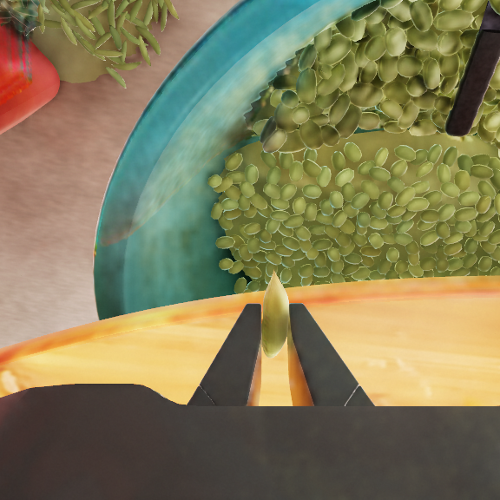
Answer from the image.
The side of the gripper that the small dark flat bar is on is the right.
